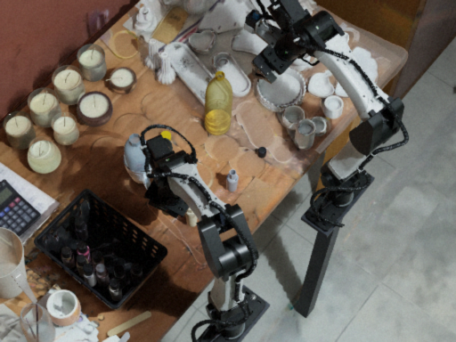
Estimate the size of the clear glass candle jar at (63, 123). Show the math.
True span ≈ 8.4 cm
Edge pixels: (61, 112), (69, 144)
Span in pixels = √((69 − 61)² + (144 − 112)²) = 33 px
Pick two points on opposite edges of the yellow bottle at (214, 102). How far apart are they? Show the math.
True span ≈ 6.8 cm
Edge pixels: (205, 102), (232, 103)
Span in pixels = √((232 − 205)² + (103 − 102)²) = 27 px
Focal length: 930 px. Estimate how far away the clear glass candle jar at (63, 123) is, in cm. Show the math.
Distance from the camera = focal length × true span / span in pixels = 930 × 8.4 / 33 = 236.7 cm
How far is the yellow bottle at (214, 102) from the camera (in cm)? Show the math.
Distance from the camera = focal length × true span / span in pixels = 930 × 6.8 / 27 = 234.2 cm
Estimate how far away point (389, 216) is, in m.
3.23
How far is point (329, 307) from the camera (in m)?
3.06
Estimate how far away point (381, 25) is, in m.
2.95
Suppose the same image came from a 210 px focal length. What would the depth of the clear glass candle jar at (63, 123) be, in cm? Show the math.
Distance from the camera = focal length × true span / span in pixels = 210 × 8.4 / 33 = 53.5 cm
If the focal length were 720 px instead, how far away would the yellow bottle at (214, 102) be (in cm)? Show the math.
Distance from the camera = focal length × true span / span in pixels = 720 × 6.8 / 27 = 181.3 cm
